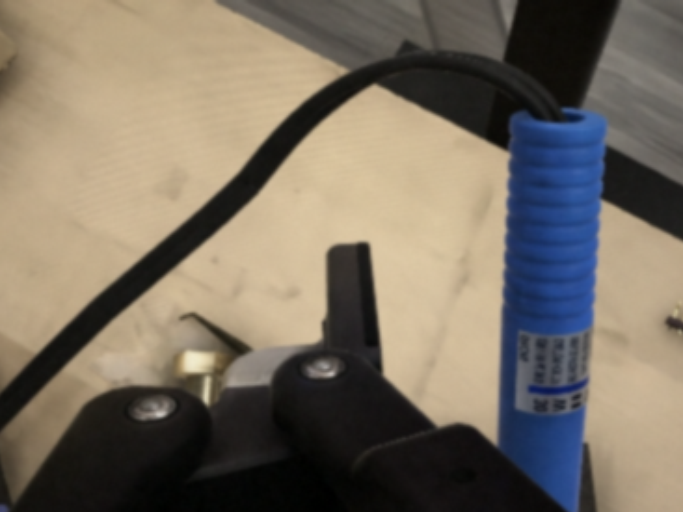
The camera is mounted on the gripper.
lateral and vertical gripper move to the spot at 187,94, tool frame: 3.2 in to the left; 1.1 in down
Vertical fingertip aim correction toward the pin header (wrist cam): Down
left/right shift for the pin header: 2.9 in to the right
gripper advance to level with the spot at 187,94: 8.6 in
